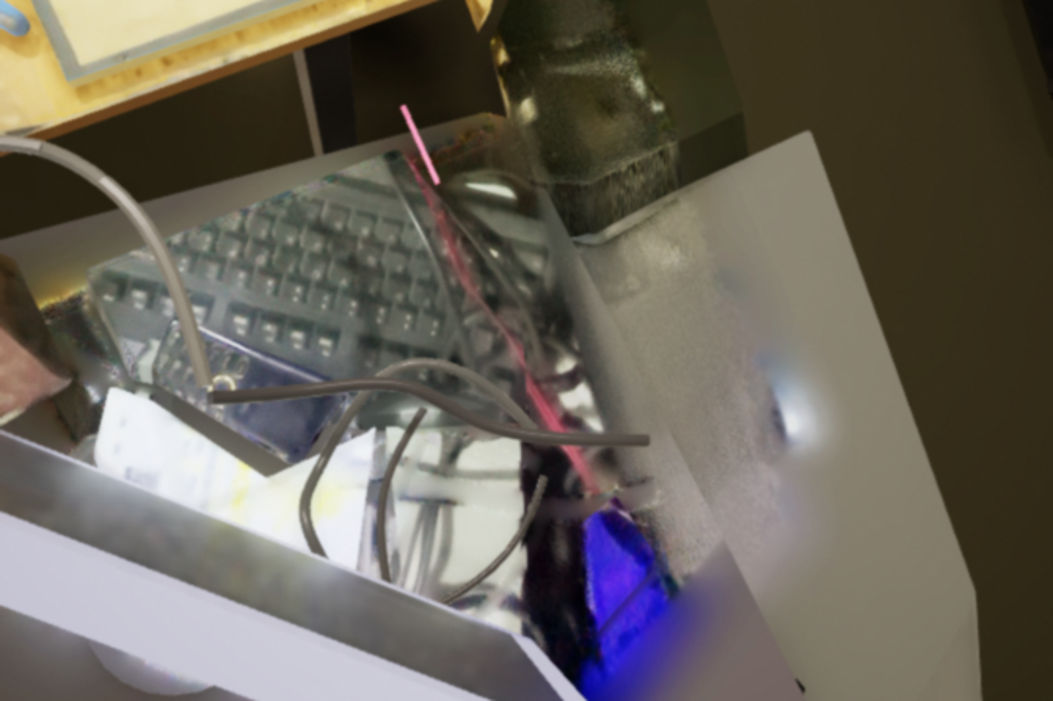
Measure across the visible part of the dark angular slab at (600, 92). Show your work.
Actual size ≈ 18.3 cm
Edges: (513, 123), (723, 50)
Size in the image = √((723 − 513)² + (123 − 50)²) = 222 px
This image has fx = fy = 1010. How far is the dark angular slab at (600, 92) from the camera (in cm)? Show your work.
Depth = focal length × actual size ÷ size in the image = 1010 × 18.3 ÷ 222 = 83.3 cm
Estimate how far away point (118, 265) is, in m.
0.676
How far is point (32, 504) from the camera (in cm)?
37.7
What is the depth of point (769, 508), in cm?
79.4
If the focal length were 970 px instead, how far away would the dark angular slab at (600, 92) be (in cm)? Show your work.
Depth = focal length × actual size ÷ size in the image = 970 × 18.3 ÷ 222 = 80.0 cm
